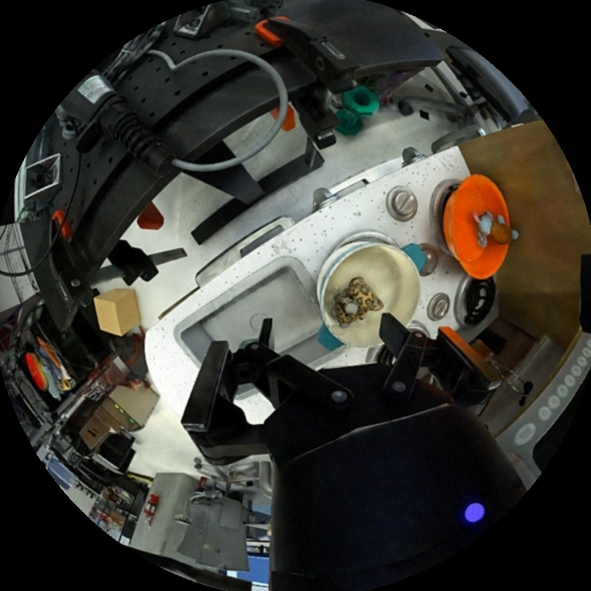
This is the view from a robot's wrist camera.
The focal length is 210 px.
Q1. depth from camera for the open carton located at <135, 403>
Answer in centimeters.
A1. approximately 90.0 centimeters

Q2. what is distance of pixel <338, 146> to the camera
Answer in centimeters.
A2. approximately 69.5 centimeters

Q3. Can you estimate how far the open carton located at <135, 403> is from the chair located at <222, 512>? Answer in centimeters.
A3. approximately 101.4 centimeters

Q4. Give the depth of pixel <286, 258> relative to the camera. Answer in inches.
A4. approximately 11.0 inches

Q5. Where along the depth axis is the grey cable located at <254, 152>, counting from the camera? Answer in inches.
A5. approximately 4.2 inches

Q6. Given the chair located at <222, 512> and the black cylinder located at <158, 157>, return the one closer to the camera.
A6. the black cylinder

